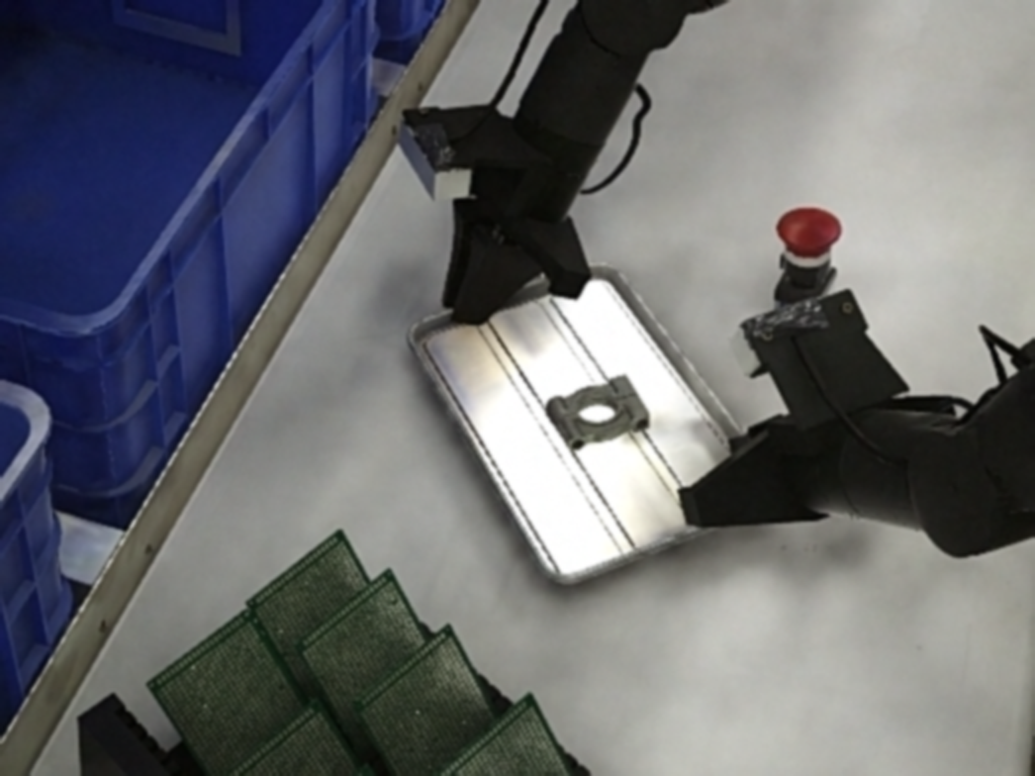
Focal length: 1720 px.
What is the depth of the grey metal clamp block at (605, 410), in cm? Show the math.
Real span ≈ 5.2 cm
Edge pixels: (556, 427), (640, 400)
Span in pixels = √((640 - 556)² + (427 - 400)²) = 88 px
Distance from the camera = focal length · real span / span in pixels = 1720 · 5.2 / 88 = 101.6 cm
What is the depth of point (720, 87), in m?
1.280
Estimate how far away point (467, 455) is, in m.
1.027
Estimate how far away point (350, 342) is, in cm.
110.6
